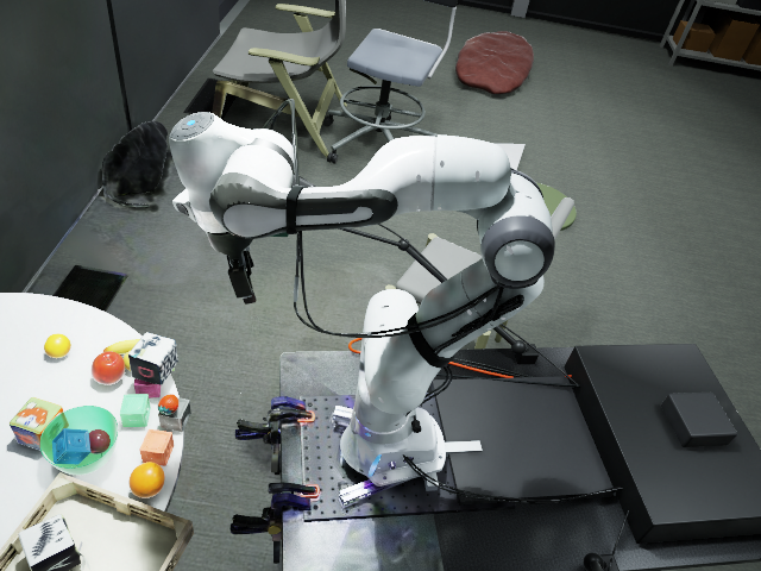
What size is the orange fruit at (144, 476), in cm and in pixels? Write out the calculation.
Physical size ≈ 7.0 cm
Edge pixels: (135, 468), (159, 491)
Size in the image = √((159 − 135)² + (491 − 468)²) = 33 px
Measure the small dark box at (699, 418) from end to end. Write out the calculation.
Physical size ≈ 12.9 cm
Edge pixels: (674, 432), (721, 407)
Size in the image = √((721 − 674)² + (432 − 407)²) = 53 px
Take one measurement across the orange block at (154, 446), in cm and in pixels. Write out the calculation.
Physical size ≈ 6.7 cm
Edge pixels: (141, 444), (172, 450)
Size in the image = √((172 − 141)² + (450 − 444)²) = 32 px
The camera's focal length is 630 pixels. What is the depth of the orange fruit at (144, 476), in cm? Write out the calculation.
Depth = focal length × physical size ÷ size in the image = 630 × 7.0 ÷ 33 = 133.6 cm
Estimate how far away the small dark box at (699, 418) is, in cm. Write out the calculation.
Depth = focal length × physical size ÷ size in the image = 630 × 12.9 ÷ 53 = 153.3 cm
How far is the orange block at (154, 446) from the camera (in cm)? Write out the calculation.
Depth = focal length × physical size ÷ size in the image = 630 × 6.7 ÷ 32 = 131.9 cm
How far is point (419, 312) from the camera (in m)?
1.06
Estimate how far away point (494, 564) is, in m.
1.28
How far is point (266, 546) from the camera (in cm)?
203.4
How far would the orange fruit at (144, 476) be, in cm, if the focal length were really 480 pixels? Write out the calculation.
Depth = focal length × physical size ÷ size in the image = 480 × 7.0 ÷ 33 = 101.8 cm
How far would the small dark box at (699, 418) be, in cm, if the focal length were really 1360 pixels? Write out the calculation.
Depth = focal length × physical size ÷ size in the image = 1360 × 12.9 ÷ 53 = 331.0 cm
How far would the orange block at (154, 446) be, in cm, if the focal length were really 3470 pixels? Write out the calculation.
Depth = focal length × physical size ÷ size in the image = 3470 × 6.7 ÷ 32 = 726.5 cm
